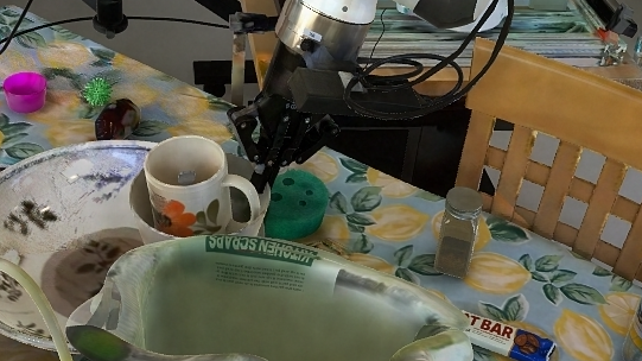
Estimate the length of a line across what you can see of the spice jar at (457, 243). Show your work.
Real span ≈ 4.1 cm
Edge pixels: (438, 240), (473, 247)
Apparent span = √((473 - 438)² + (247 - 240)²) = 36 px
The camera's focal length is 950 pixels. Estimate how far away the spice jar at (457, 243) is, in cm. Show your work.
Depth = focal length × real span / apparent span = 950 × 4.1 / 36 = 108.2 cm
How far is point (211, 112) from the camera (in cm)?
135.4
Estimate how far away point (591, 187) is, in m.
1.199
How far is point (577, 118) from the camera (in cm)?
118.3
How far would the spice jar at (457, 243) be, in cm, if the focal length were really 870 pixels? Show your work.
Depth = focal length × real span / apparent span = 870 × 4.1 / 36 = 99.1 cm
